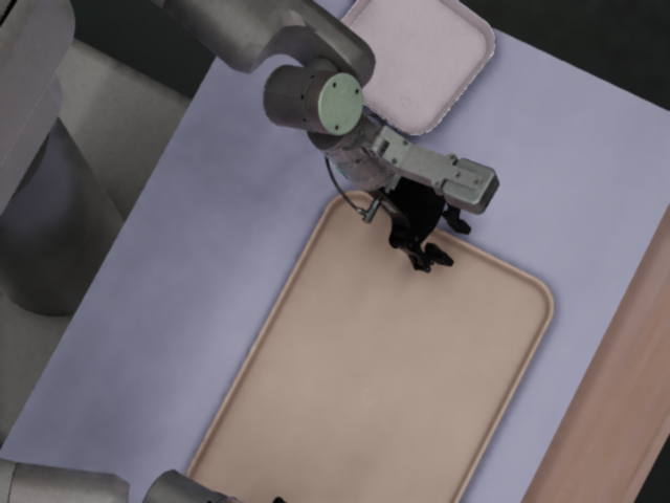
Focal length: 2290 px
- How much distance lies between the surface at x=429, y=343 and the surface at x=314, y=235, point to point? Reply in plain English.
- The distance is about 0.16 m.
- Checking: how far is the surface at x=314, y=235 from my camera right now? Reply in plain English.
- The depth is 2.37 m.
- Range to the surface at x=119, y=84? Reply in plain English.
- I'd estimate 2.79 m.
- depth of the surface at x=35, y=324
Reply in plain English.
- About 2.74 m.
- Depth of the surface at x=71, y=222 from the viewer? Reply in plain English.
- 2.38 m or so.
